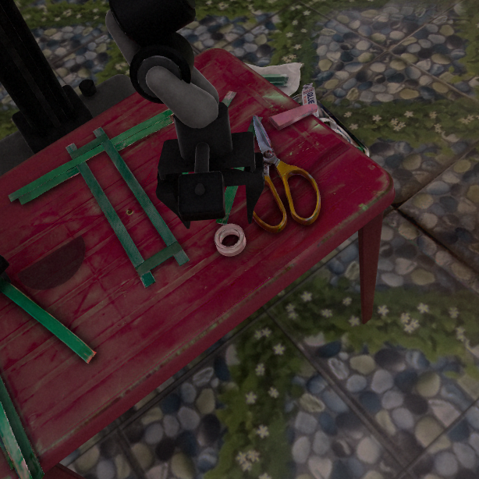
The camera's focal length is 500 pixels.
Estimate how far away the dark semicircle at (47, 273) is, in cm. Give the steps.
Physical size ≈ 8.8 cm
Edges: (27, 286), (84, 251)
Apparent size = sqrt((84 - 27)^2 + (286 - 251)^2) = 67 px
Distance from the camera = focal length * physical size / apparent size = 500 * 8.8 / 67 = 65.7 cm
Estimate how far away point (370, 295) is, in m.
0.953
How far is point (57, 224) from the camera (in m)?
0.729
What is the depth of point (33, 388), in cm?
59.8
